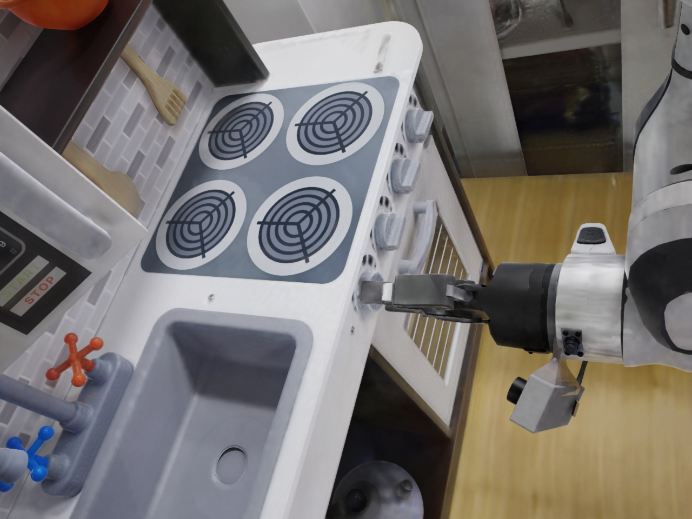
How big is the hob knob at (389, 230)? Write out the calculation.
True size ~ 3.9 cm
Opposite edges: (386, 250), (392, 213)
Apparent size = sqrt((392 - 386)**2 + (250 - 213)**2) = 37 px
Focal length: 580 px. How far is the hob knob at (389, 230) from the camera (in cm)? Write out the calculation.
Depth = focal length * true size / apparent size = 580 * 3.9 / 37 = 61.1 cm
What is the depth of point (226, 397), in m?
0.60
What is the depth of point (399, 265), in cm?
65.7
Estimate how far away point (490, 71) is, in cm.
106.3
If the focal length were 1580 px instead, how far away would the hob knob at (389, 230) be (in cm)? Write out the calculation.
Depth = focal length * true size / apparent size = 1580 * 3.9 / 37 = 166.5 cm
